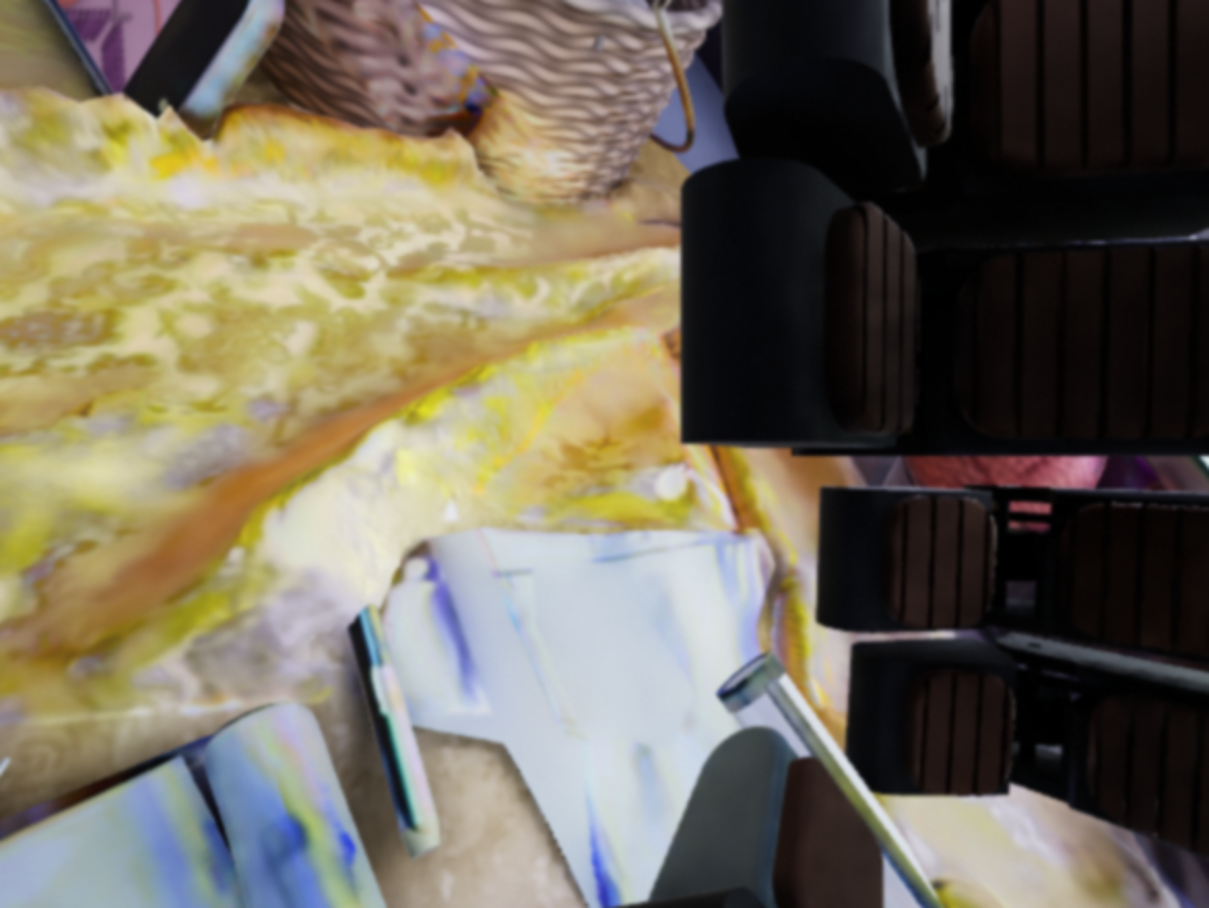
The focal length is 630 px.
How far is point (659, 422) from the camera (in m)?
0.258
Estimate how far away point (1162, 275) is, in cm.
5.8
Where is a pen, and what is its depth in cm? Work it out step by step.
Position in the image: (413, 781)
Edge pixels: (360, 611), (426, 854)
Apparent size = √((426 − 360)² + (854 − 611)²) = 252 px
Physical size ≈ 6.4 cm
Distance = focal length × physical size / apparent size = 630 × 6.4 / 252 = 16.0 cm
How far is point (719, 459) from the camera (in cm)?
28.1
